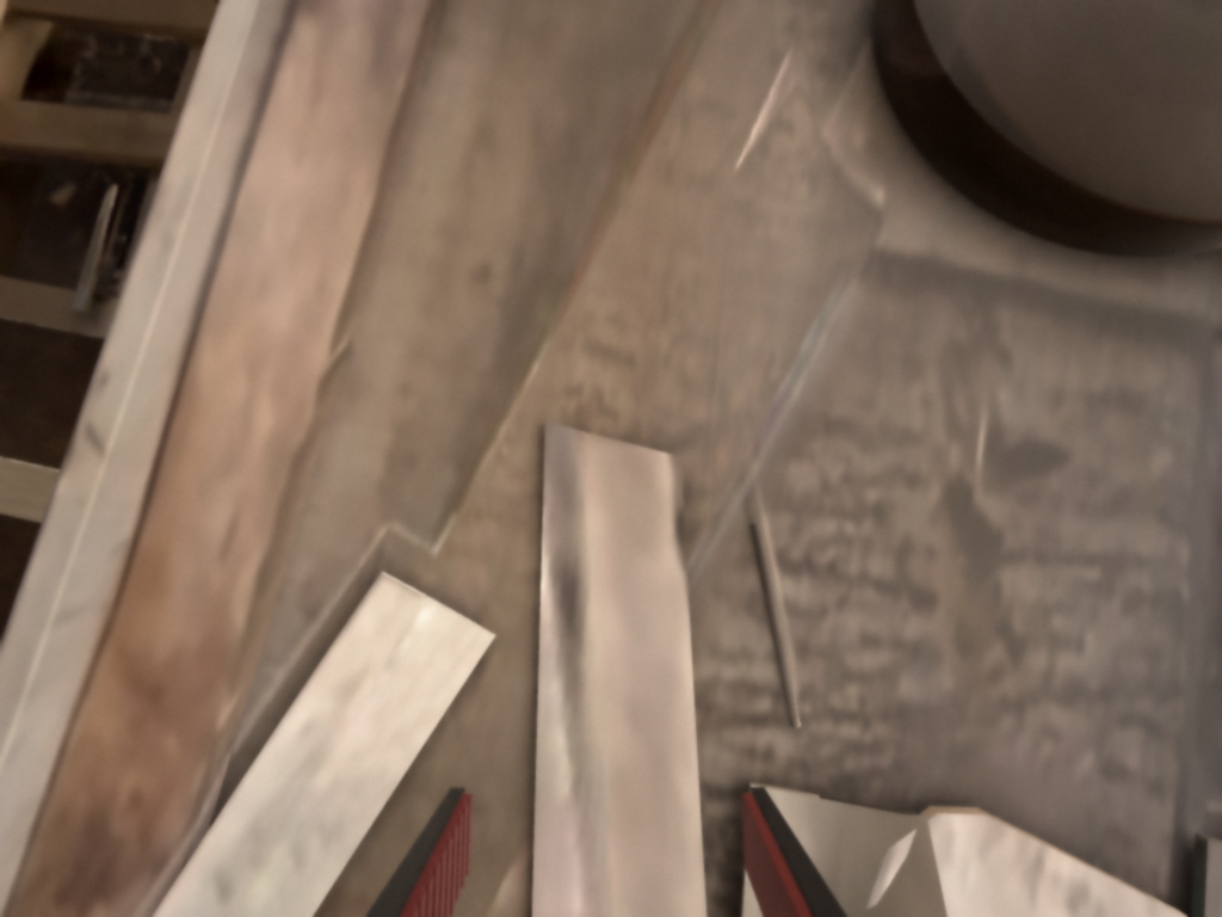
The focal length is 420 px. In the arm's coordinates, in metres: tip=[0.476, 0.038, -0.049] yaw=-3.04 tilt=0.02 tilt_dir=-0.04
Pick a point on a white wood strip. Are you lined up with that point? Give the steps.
White wood strip: at (415, 650)
Going straight down, the gripper lands at: (609, 754)
Error right in the picture ≈ -0.079 m
Error up in the picture ≈ 0.041 m
Picture right, in the arm's axes = (cos(yaw), sin(yaw)) = (cos(-3.04), sin(-3.04)) = (-0.995, -0.101)
Picture up, in the arm's axes = (-sin(yaw), cos(yaw)) = (0.101, -0.995)
Move = error right * picture right + error up * picture up = -0.079 * (-0.995, -0.101) + 0.041 * (0.101, -0.995) = (0.083, -0.033) m
Goal = tip + move = (0.476, 0.038) + (0.083, -0.033) = (0.559, 0.005) m
Distance to move = sqrt(0.083^2 + (-0.033)^2) = 0.089 m
Lined up (within 0.02 m)? 0.089 >= 0.02, so no
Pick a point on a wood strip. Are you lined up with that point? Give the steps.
Wood strip: at (629, 504)
Going straight down, the gripper lands at: (609, 754)
Error right in the picture ≈ 0.009 m
Error up in the picture ≈ 0.101 m
Picture right, in the arm's axes = (cos(yaw), sin(yaw)) = (cos(-3.04), sin(-3.04)) = (-0.995, -0.101)
Picture up, in the arm's axes = (-sin(yaw), cos(yaw)) = (0.101, -0.995)
Move = error right * picture right + error up * picture up = 0.009 * (-0.995, -0.101) + 0.101 * (0.101, -0.995) = (0.001, -0.101) m
Goal = tip + move = (0.476, 0.038) + (0.001, -0.101) = (0.477, -0.063) m
Distance to move = sqrt(0.001^2 + (-0.101)^2) = 0.101 m
Lined up (within 0.02 m)? 0.101 >= 0.02, so no
